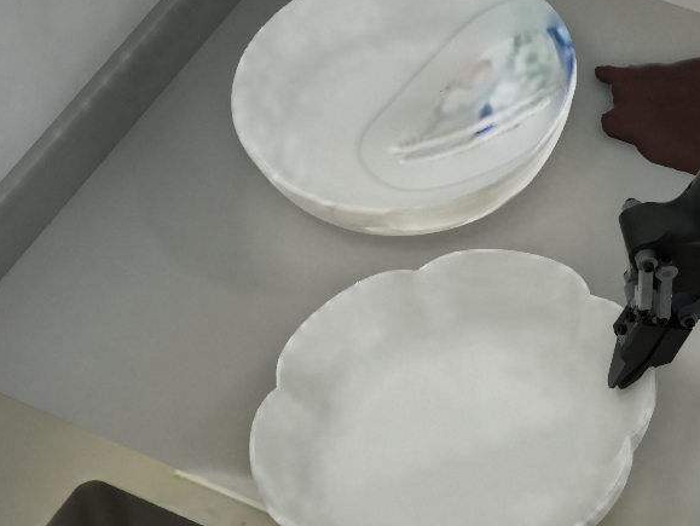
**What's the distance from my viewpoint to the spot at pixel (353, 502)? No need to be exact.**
Approximately 1.6 metres

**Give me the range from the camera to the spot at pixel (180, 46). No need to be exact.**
Approximately 1.8 metres

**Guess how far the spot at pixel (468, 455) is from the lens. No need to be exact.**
Approximately 1.6 metres

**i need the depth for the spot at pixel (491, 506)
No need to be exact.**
Approximately 1.6 metres

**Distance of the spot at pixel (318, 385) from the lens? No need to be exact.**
Approximately 1.7 metres

